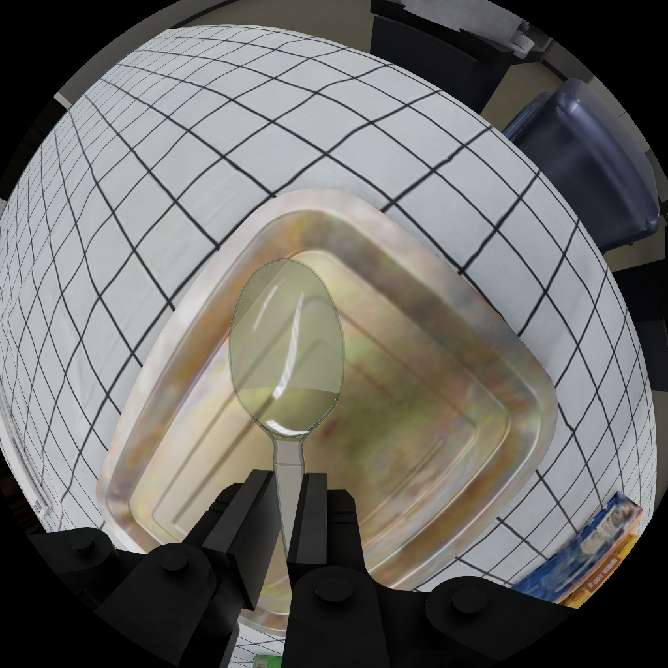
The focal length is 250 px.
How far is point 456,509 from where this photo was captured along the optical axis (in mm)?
99

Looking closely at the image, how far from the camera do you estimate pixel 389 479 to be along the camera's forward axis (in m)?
0.10

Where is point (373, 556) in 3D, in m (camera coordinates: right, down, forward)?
(0.022, 0.125, 0.102)

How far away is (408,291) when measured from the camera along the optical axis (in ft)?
0.33

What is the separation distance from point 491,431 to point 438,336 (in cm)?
5.9

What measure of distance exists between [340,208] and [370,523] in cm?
14.8

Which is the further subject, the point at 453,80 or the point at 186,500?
the point at 453,80

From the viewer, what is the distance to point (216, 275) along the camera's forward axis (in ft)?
0.31

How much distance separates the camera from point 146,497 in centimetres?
10.4

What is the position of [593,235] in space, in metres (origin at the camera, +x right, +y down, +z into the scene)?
(0.348, -0.133, 0.192)

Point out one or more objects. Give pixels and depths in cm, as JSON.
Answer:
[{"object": "translucent spoon", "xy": [290, 382], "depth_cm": 6.8}]

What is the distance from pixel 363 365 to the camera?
10.5 cm

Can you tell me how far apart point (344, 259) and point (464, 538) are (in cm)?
15.3

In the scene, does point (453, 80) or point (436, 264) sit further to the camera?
point (453, 80)

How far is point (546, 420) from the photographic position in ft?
0.30

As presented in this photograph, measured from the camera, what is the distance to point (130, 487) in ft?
0.33

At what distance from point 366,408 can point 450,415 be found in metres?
0.04
